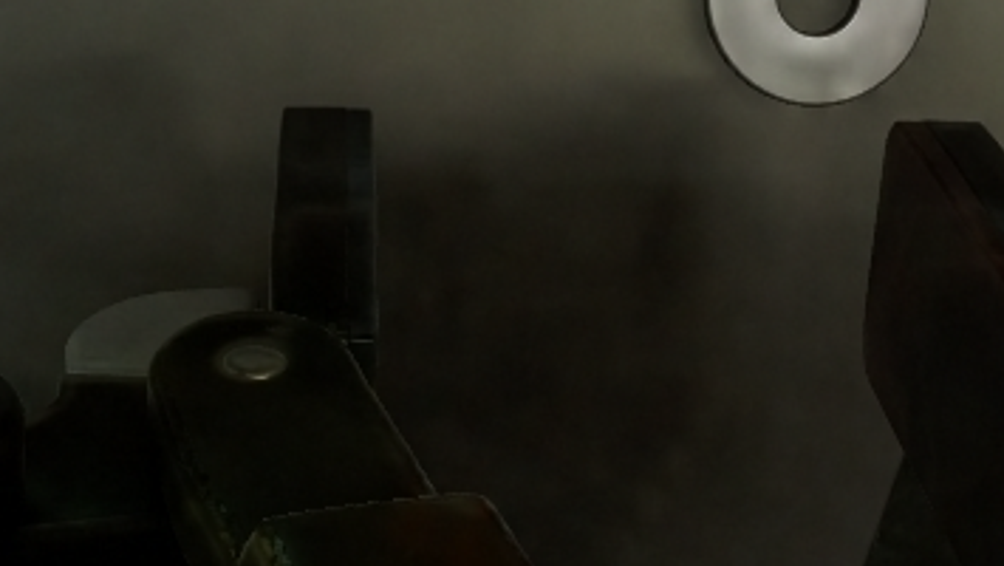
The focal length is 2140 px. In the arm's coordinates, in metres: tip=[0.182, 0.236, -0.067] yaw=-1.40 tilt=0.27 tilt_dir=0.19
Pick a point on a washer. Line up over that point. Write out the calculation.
Washer: at (858, 72)
Spot straight below the gripper: (560, 185)
Error right in the picture ~ 0.025 m
Error up in the picture ~ 0.011 m
Picture right, in the arm's axes = (cos(yaw), sin(yaw)) = (cos(-1.40), sin(-1.40)) = (0.170, -0.985)
Picture up, in the arm's axes = (-sin(yaw), cos(yaw)) = (0.985, 0.170)
Move = error right * picture right + error up * picture up = 0.025 * (0.170, -0.985) + 0.011 * (0.985, 0.170) = (0.015, -0.023) m
New position = tip + move = (0.182, 0.236) + (0.015, -0.023) = (0.197, 0.213) m
Distance to move = sqrt(0.015**2 + (-0.023)**2) = 0.027 m
Lined up before moving (within 0.02 m)? 0.027 >= 0.02, so no
